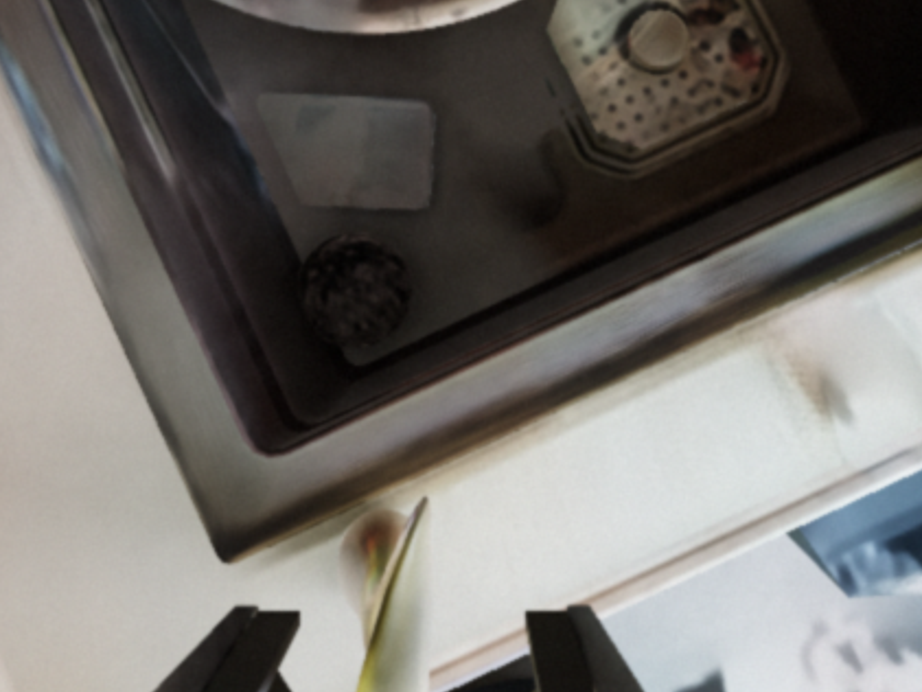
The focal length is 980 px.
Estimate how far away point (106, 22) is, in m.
0.419
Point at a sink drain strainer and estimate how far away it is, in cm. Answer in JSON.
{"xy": [649, 51], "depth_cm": 56.1}
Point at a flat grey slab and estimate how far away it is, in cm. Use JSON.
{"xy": [393, 165], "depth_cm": 56.3}
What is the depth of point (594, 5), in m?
0.569
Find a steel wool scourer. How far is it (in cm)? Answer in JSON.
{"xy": [355, 301], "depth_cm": 52.9}
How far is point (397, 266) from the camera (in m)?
0.539
